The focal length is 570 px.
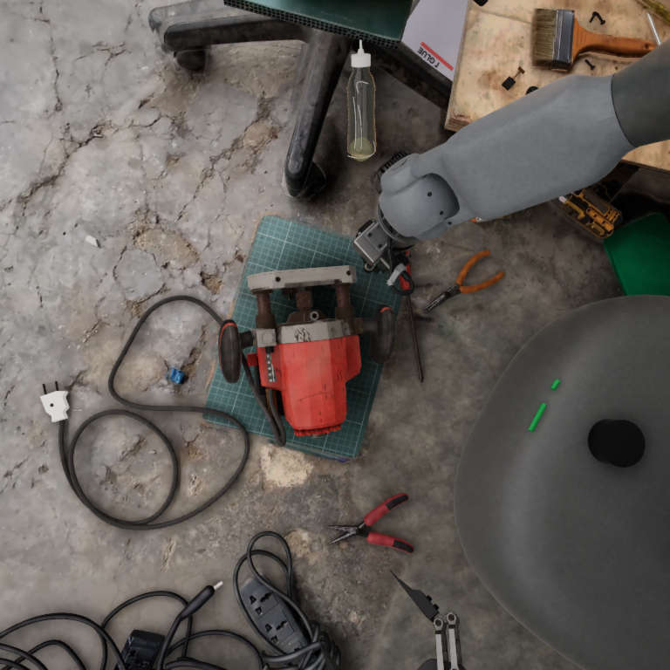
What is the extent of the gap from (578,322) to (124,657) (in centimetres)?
85.6

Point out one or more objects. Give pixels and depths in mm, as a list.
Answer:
- wide orange paintbrush (563,48): 896 mm
- cord-wrapped power strip (285,642): 894 mm
- wheeled stand (327,20): 665 mm
- clear bottle (365,138): 993 mm
- red router (302,361): 873 mm
- dark grey power cord (58,404): 936 mm

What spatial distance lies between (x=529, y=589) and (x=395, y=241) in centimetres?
48.7

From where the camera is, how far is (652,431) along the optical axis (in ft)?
2.488

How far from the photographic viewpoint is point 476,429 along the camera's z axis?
0.899 m

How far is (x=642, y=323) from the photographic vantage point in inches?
31.07

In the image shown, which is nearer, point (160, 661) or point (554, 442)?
point (554, 442)

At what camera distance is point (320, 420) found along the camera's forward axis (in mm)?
886

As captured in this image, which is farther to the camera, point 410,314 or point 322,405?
point 410,314

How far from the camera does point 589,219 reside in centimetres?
103.1

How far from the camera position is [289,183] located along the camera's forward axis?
948 millimetres

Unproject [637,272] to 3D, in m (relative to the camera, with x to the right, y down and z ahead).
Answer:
(0.562, -0.116, 1.062)

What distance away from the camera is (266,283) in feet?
2.782

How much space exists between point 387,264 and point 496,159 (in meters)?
0.217

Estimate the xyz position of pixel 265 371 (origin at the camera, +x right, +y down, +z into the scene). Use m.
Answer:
(-0.108, 0.056, 0.887)

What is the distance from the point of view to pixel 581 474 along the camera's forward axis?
0.748m

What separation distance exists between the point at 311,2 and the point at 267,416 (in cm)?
57.2

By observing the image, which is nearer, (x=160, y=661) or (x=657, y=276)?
(x=160, y=661)
